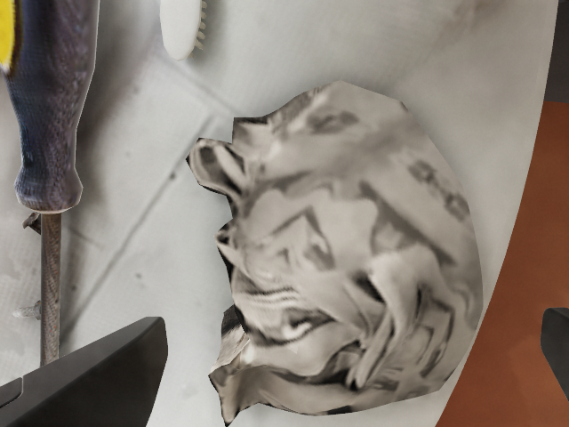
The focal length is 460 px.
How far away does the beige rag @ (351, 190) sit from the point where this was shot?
12.8 cm, roughly.

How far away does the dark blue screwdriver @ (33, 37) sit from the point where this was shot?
12.2 cm, roughly.

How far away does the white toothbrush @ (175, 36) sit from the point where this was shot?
13.2 cm, roughly.

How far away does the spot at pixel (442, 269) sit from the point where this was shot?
12.4 cm, roughly.

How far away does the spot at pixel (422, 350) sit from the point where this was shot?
12.7 cm, roughly.

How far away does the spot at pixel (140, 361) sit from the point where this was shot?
9.2 cm, roughly.

